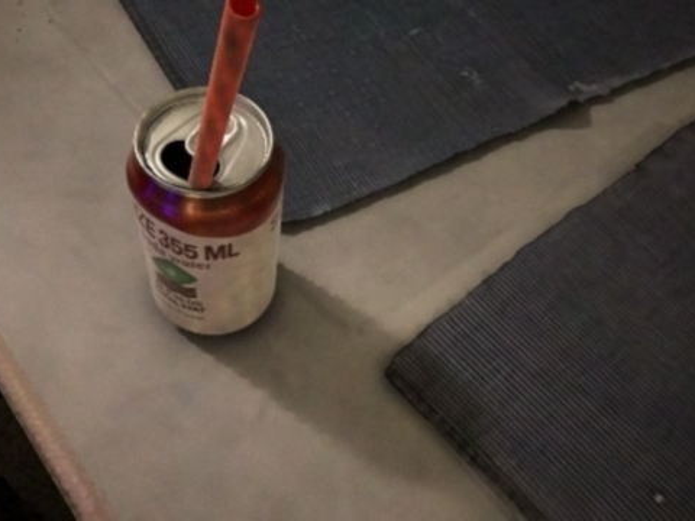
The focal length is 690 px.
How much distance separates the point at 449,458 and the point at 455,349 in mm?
57

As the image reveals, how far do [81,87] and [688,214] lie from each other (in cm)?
38.6

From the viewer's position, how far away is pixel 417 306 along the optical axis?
38.1cm

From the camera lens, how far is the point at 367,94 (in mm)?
453

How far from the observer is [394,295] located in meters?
0.382

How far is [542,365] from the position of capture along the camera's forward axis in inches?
14.55

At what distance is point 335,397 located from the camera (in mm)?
348

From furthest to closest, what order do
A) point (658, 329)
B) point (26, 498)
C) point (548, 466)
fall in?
1. point (26, 498)
2. point (658, 329)
3. point (548, 466)

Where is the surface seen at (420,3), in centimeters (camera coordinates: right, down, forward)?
(5.3, -18.7, 50.5)

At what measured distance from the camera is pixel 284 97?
0.443 metres

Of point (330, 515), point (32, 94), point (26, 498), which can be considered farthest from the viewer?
point (26, 498)

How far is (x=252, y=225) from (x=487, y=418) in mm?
162

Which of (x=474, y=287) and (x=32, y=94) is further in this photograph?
(x=32, y=94)

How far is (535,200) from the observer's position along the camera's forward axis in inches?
16.88

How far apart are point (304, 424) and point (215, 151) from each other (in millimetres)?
163

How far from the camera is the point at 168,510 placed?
0.311 m

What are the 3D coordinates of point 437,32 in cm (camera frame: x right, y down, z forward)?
(6.4, -16.1, 49.2)

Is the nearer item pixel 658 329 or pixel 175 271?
pixel 175 271

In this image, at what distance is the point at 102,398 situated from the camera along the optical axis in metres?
0.332

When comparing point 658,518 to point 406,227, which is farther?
point 406,227

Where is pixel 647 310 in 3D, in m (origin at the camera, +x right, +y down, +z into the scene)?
(0.167, 0.028, 0.395)

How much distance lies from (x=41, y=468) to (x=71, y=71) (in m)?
0.780

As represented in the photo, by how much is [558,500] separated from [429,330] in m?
0.102
